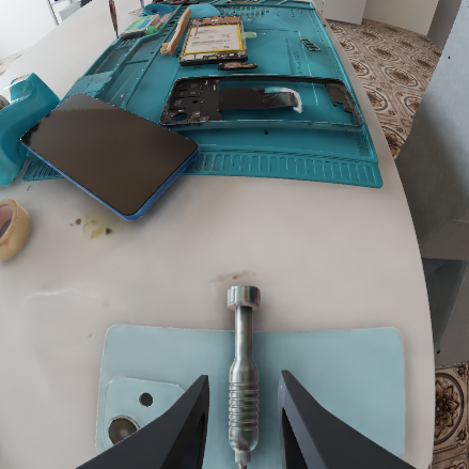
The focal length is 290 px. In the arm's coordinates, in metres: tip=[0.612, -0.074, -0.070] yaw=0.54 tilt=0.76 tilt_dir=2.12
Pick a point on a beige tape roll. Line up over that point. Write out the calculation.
Beige tape roll: at (10, 240)
Going straight down, the gripper lands at: (243, 383)
Offset right in the picture: about -0.167 m
Offset up in the picture: about 0.075 m
Picture right, in the arm's axes = (cos(yaw), sin(yaw)) = (cos(0.54), sin(0.54)) = (0.858, 0.514)
Picture up, in the arm's axes = (-sin(yaw), cos(yaw)) = (-0.514, 0.858)
Move = offset right * picture right + offset up * picture up = -0.167 * (0.858, 0.514) + 0.075 * (-0.514, 0.858) = (-0.182, -0.021) m
Goal = tip + move = (0.612, -0.074) + (-0.182, -0.021) = (0.430, -0.095) m
Distance to move = sqrt((-0.182)^2 + (-0.021)^2) = 0.183 m
Lined up before the move (within 0.02 m)? 0.183 >= 0.02, so no
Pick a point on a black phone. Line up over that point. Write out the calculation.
Black phone: at (139, 158)
Going straight down, the gripper lands at: (243, 383)
Offset right in the picture: about -0.074 m
Offset up in the picture: about 0.138 m
Picture right, in the arm's axes = (cos(yaw), sin(yaw)) = (cos(0.54), sin(0.54)) = (0.858, 0.514)
Picture up, in the arm's axes = (-sin(yaw), cos(yaw)) = (-0.514, 0.858)
Move = offset right * picture right + offset up * picture up = -0.074 * (0.858, 0.514) + 0.138 * (-0.514, 0.858) = (-0.134, 0.080) m
Goal = tip + move = (0.612, -0.074) + (-0.134, 0.080) = (0.478, 0.006) m
Distance to move = sqrt((-0.134)^2 + 0.080^2) = 0.156 m
Lined up before the move (within 0.02 m)? 0.156 >= 0.02, so no
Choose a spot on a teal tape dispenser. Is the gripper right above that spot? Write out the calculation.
Teal tape dispenser: at (12, 122)
Going straight down, the gripper lands at: (243, 383)
Offset right in the picture: about -0.212 m
Offset up in the picture: about 0.187 m
Picture right, in the arm's axes = (cos(yaw), sin(yaw)) = (cos(0.54), sin(0.54)) = (0.858, 0.514)
Picture up, in the arm's axes = (-sin(yaw), cos(yaw)) = (-0.514, 0.858)
Move = offset right * picture right + offset up * picture up = -0.212 * (0.858, 0.514) + 0.187 * (-0.514, 0.858) = (-0.278, 0.051) m
Goal = tip + move = (0.612, -0.074) + (-0.278, 0.051) = (0.334, -0.023) m
Distance to move = sqrt((-0.278)^2 + 0.051^2) = 0.283 m
Lined up (within 0.02 m)? 0.283 >= 0.02, so no
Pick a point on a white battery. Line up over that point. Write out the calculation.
White battery: at (227, 43)
Going straight down, the gripper lands at: (243, 383)
Offset right in the picture: about -0.021 m
Offset up in the picture: about 0.333 m
Picture right, in the arm's axes = (cos(yaw), sin(yaw)) = (cos(0.54), sin(0.54)) = (0.858, 0.514)
Picture up, in the arm's axes = (-sin(yaw), cos(yaw)) = (-0.514, 0.858)
Move = offset right * picture right + offset up * picture up = -0.021 * (0.858, 0.514) + 0.333 * (-0.514, 0.858) = (-0.189, 0.275) m
Goal = tip + move = (0.612, -0.074) + (-0.189, 0.275) = (0.423, 0.201) m
Distance to move = sqrt((-0.189)^2 + 0.275^2) = 0.334 m
Lined up before the move (within 0.02 m)? 0.334 >= 0.02, so no
